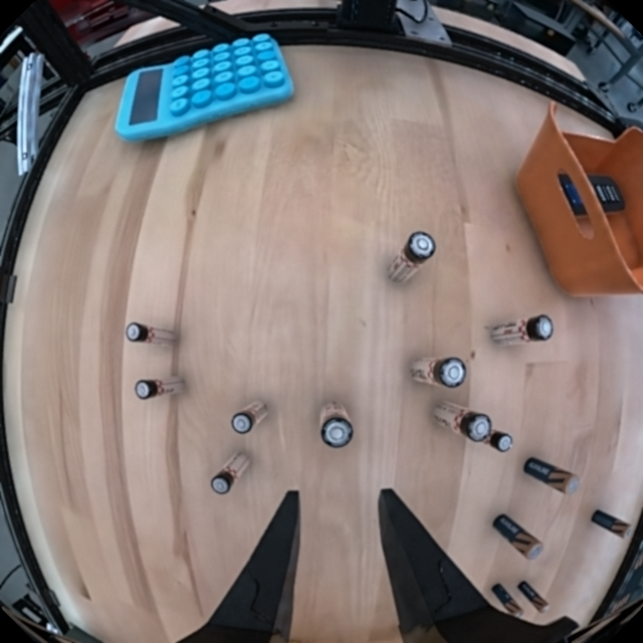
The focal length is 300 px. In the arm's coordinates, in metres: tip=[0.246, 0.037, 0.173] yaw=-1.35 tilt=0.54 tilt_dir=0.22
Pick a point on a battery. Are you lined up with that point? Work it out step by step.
Battery: at (338, 423)
Where the gripper would land: (334, 444)
Error right in the picture ≈ -0.001 m
Error up in the picture ≈ 0.024 m
Picture right, in the arm's axes = (cos(yaw), sin(yaw)) = (cos(-1.35), sin(-1.35)) = (0.219, -0.976)
Picture up, in the arm's axes = (-sin(yaw), cos(yaw)) = (0.976, 0.219)
Move = error right × picture right + error up × picture up = -0.001 × (0.219, -0.976) + 0.024 × (0.976, 0.219) = (0.023, 0.006) m
Goal = tip + move = (0.246, 0.037) + (0.023, 0.006) = (0.269, 0.043) m
Distance to move = √(0.023² + 0.006²) = 0.024 m
Lined up (within 0.02 m)? 0.024 ≥ 0.02, so no
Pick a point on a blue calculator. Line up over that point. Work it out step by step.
Blue calculator: at (192, 104)
Where the gripper would land: (334, 444)
Error right in the picture ≈ -0.116 m
Error up in the picture ≈ 0.252 m
Picture right, in the arm's axes = (cos(yaw), sin(yaw)) = (cos(-1.35), sin(-1.35)) = (0.219, -0.976)
Picture up, in the arm's axes = (-sin(yaw), cos(yaw)) = (0.976, 0.219)
Move = error right × picture right + error up × picture up = -0.116 × (0.219, -0.976) + 0.252 × (0.976, 0.219) = (0.221, 0.168) m
Goal = tip + move = (0.246, 0.037) + (0.221, 0.168) = (0.467, 0.205) m
Distance to move = √(0.221² + 0.168²) = 0.278 m
Already lined up (within 0.02 m)? 0.278 ≥ 0.02, so no
